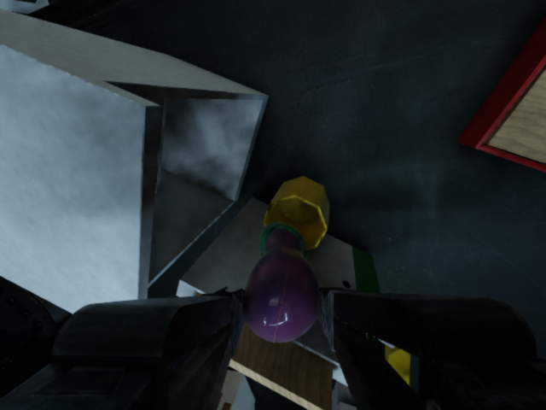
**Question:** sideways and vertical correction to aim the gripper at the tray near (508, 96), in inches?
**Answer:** right: 5.9, then up: 4.7

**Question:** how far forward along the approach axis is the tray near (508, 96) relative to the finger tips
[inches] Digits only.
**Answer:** 1.2

